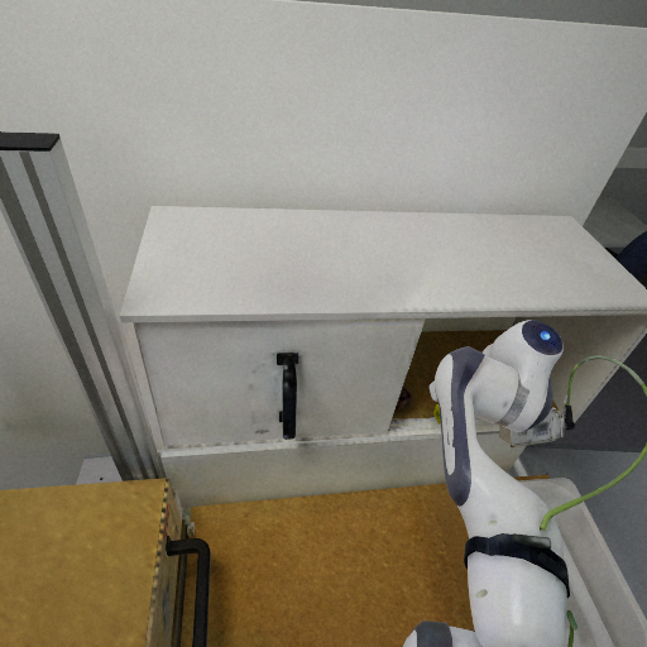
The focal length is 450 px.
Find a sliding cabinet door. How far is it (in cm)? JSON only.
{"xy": [191, 393], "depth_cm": 87.0}
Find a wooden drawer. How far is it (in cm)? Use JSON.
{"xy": [172, 531], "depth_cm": 97.5}
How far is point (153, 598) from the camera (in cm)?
80.0
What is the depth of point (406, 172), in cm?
101.9
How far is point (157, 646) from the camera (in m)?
0.802
